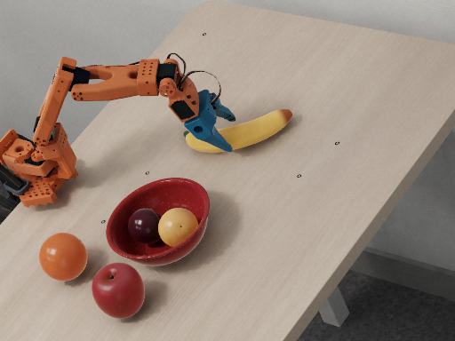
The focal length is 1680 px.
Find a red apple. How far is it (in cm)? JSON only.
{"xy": [124, 289], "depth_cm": 239.4}
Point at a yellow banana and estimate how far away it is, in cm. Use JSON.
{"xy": [267, 128], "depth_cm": 260.2}
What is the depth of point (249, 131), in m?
2.601
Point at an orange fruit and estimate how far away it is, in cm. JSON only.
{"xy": [57, 265], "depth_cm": 249.4}
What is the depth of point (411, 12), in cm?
271.0
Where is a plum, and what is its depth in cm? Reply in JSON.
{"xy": [141, 232], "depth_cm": 249.8}
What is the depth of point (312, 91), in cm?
266.7
